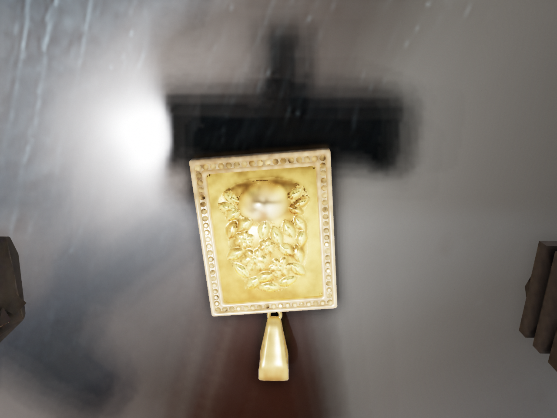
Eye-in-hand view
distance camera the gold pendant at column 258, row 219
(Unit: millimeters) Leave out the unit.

118

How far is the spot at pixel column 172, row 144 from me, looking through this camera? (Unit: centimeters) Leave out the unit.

11.7

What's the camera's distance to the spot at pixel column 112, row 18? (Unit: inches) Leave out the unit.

4.2

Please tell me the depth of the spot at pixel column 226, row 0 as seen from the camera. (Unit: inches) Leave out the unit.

4.2

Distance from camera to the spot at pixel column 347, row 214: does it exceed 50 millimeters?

yes

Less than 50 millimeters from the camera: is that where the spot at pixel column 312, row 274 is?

no

